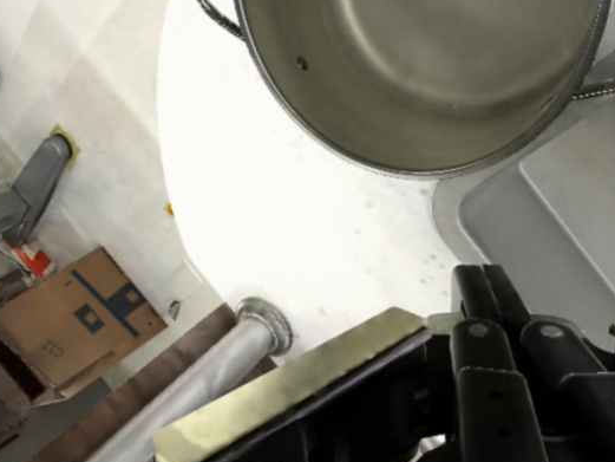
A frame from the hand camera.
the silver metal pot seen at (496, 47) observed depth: 224 millimeters.
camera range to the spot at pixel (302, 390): 97 millimeters.
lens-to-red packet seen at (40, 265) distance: 1719 millimeters.
